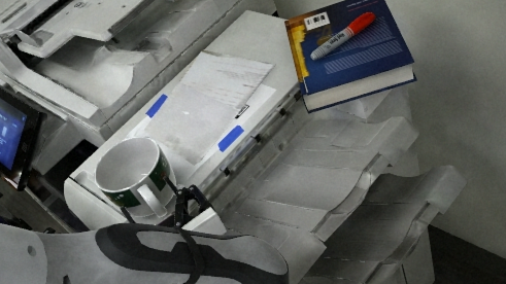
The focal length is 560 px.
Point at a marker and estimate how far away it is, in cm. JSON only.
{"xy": [326, 45], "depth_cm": 99.7}
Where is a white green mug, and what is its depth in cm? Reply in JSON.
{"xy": [123, 169], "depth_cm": 99.6}
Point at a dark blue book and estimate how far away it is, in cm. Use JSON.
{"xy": [365, 71], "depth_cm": 94.6}
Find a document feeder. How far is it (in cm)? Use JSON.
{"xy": [97, 52], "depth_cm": 128.3}
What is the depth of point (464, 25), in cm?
113.6
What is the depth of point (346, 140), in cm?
99.1
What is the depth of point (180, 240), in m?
0.572
